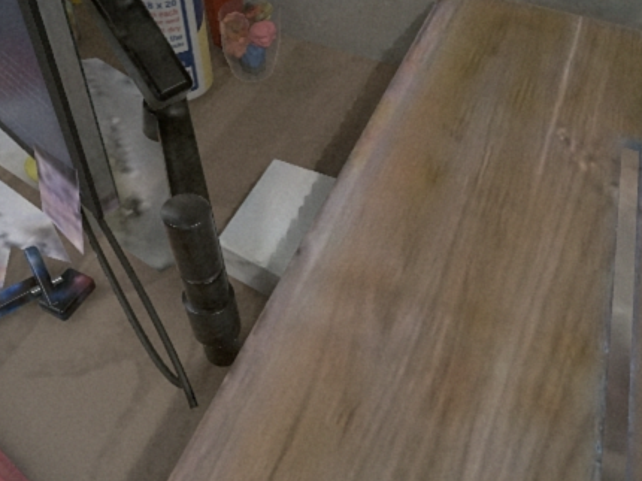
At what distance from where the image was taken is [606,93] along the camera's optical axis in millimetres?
612

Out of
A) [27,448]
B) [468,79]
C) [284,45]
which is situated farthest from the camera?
[284,45]

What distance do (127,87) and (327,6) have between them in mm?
322

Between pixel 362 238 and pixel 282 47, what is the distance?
0.517 metres

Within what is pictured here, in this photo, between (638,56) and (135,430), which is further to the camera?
(638,56)

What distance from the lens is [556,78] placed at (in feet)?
2.050

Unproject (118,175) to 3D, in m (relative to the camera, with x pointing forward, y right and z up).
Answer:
(0.708, -0.255, 0.082)

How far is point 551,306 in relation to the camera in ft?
1.460

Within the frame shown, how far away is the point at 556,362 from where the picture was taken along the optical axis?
41.7cm

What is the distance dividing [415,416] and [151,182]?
460 millimetres

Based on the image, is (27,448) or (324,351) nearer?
(324,351)

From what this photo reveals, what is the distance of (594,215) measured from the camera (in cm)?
50.4

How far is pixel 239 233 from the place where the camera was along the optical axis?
0.590 m

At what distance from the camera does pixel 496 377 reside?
40.8 centimetres

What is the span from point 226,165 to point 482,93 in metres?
0.328

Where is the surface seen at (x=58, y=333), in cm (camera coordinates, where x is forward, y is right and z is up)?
(57.5, -26.6, -9.5)

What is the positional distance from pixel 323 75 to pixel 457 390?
0.578 metres

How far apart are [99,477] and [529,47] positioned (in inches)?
25.20

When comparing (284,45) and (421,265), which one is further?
(284,45)

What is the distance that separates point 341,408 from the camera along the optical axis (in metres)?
0.390

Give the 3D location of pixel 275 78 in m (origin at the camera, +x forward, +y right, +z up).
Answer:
(0.837, -0.068, 0.243)

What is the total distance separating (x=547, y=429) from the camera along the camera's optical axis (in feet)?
1.268

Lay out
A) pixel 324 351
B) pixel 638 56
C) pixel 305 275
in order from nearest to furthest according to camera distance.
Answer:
pixel 324 351, pixel 305 275, pixel 638 56
